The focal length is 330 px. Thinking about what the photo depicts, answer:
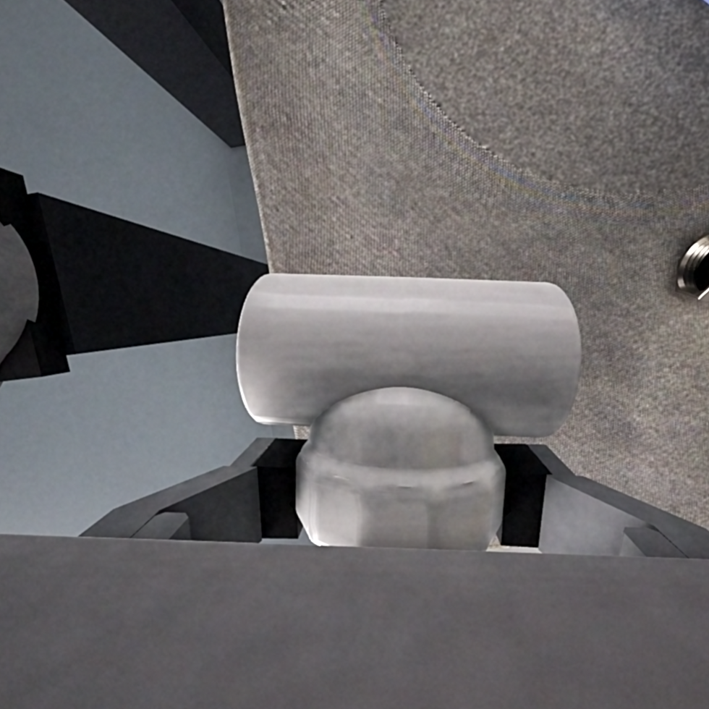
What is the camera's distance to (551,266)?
0.423ft

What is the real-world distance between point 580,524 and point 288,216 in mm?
148

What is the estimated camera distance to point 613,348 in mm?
128

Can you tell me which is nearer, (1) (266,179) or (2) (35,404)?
(1) (266,179)

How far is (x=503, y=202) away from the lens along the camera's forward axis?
0.129m

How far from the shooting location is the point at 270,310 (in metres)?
0.064

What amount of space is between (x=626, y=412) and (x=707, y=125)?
11.6 centimetres

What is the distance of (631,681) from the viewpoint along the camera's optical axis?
0.89 inches

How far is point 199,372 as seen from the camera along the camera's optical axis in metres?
1.042

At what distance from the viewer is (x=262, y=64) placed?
14.1 centimetres

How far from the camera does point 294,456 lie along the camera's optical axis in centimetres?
7.8

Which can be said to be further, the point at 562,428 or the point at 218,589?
the point at 562,428

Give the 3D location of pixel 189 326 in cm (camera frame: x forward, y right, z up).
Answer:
(47.2, -21.8, 4.0)

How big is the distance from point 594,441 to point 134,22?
82.5cm

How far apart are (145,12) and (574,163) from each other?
2.384ft

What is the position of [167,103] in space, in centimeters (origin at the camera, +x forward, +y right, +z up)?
(94.7, -49.6, 69.1)

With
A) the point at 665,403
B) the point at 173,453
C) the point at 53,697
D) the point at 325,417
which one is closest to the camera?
the point at 53,697
